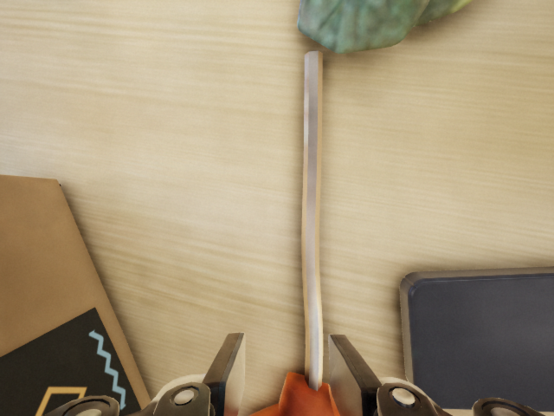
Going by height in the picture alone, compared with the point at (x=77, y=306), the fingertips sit lower.
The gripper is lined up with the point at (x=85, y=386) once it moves 3.8 inches to the left and 0.8 inches down.
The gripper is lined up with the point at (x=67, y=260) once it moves 4.7 inches to the left and 1.5 inches up.
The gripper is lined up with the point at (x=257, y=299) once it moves 0.6 inches to the left and 0.6 inches up.
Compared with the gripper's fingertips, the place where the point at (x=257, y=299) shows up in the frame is higher.
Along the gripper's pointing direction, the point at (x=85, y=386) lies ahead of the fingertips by 0.6 inches.
